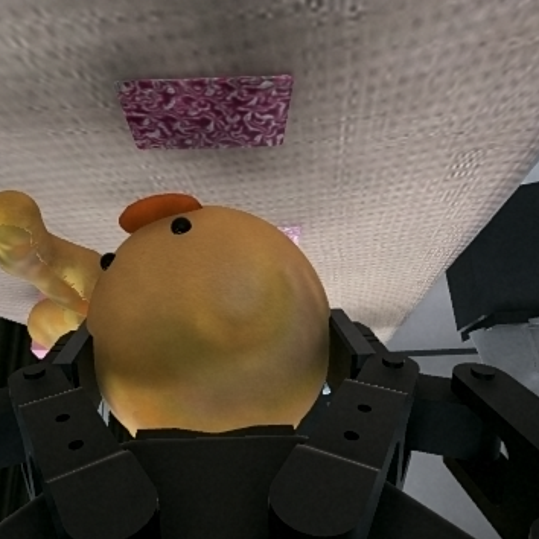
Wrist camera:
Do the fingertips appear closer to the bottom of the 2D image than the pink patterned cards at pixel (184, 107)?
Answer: yes
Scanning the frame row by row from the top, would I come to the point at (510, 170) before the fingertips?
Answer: yes
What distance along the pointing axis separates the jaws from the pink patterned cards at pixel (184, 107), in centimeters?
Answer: around 10.1 cm
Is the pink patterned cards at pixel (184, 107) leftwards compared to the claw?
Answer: yes
